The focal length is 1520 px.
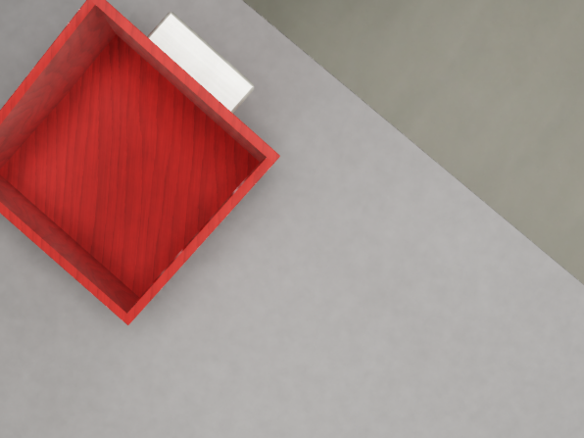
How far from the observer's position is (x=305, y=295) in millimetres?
542

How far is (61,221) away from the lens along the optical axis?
1.751ft

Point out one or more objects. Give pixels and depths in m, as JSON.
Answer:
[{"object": "red bin", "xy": [82, 181], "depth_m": 0.534}]

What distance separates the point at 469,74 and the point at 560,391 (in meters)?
0.764

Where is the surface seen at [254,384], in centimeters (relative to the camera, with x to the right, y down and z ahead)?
(-1.3, 5.9, 54.1)

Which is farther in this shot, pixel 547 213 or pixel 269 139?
pixel 547 213

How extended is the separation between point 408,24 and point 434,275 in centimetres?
76.4

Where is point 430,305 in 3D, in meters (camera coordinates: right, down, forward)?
(0.050, 0.031, 0.544)

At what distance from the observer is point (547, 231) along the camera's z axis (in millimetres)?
1292

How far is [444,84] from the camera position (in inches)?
50.61

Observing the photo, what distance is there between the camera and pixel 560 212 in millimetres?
1292

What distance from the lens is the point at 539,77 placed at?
1.289 m

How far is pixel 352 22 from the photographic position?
1.281 m

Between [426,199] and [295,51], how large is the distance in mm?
70

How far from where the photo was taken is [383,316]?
0.543m

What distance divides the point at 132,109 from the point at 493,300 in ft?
0.476

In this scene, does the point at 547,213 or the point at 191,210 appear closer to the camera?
the point at 191,210
